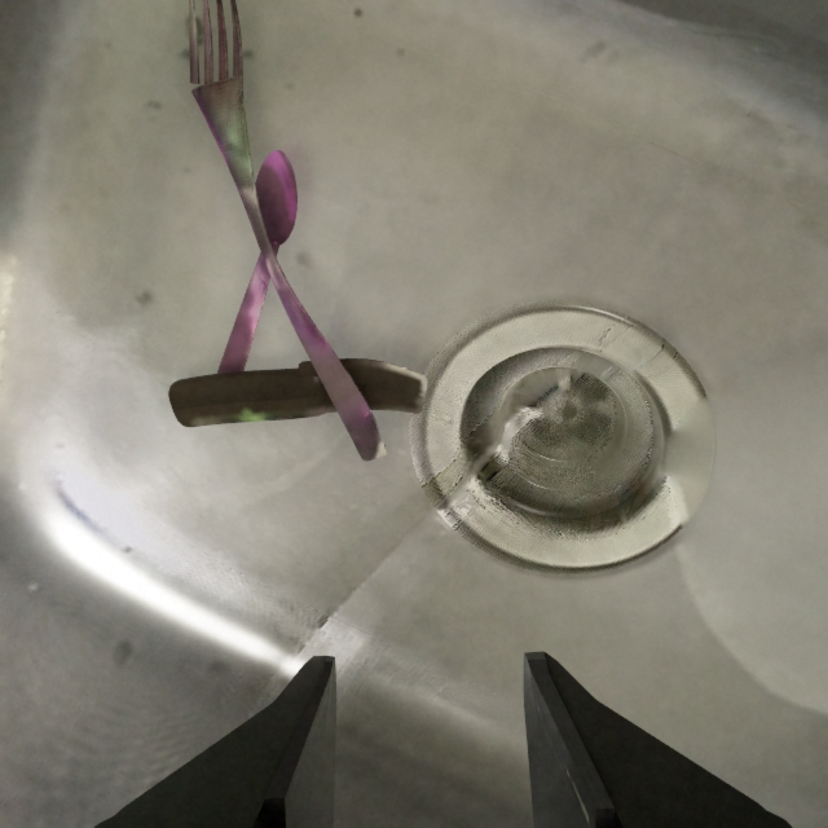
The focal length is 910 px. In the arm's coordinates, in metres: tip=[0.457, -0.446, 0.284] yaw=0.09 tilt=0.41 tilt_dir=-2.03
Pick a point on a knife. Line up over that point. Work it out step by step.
Knife: pixel (258, 390)
Spot straight below the gripper: (538, 358)
Error right in the image ≈ -0.114 m
Error up in the image ≈ -0.013 m
Image right, in the arm's axes = (cos(yaw), sin(yaw)) = (cos(0.09), sin(0.09)) = (0.996, 0.090)
Image up, in the arm's axes = (-sin(yaw), cos(yaw)) = (-0.090, 0.996)
Move = error right × image right + error up × image up = -0.114 × (0.996, 0.090) + (-0.013) × (-0.090, 0.996) = (-0.112, -0.023) m
Target = tip + move = (0.457, -0.446) + (-0.112, -0.023) = (0.345, -0.469) m
Length of the move = √((-0.112)² + (-0.023)²) = 0.114 m
Lined up before moving (within 0.02 m)? 0.114 ≥ 0.02, so no
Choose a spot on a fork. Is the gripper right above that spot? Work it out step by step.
Fork: pixel (230, 100)
Spot straight below the gripper: (538, 358)
Error right in the image ≈ -0.116 m
Error up in the image ≈ 0.102 m
Image right, in the arm's axes = (cos(yaw), sin(yaw)) = (cos(0.09), sin(0.09)) = (0.996, 0.090)
Image up, in the arm's axes = (-sin(yaw), cos(yaw)) = (-0.090, 0.996)
Move = error right × image right + error up × image up = -0.116 × (0.996, 0.090) + 0.102 × (-0.090, 0.996) = (-0.125, 0.091) m
Target = tip + move = (0.457, -0.446) + (-0.125, 0.091) = (0.332, -0.355) m
Length of the move = √((-0.125)² + 0.091²) = 0.155 m
Lined up (within 0.02 m)? 0.155 ≥ 0.02, so no
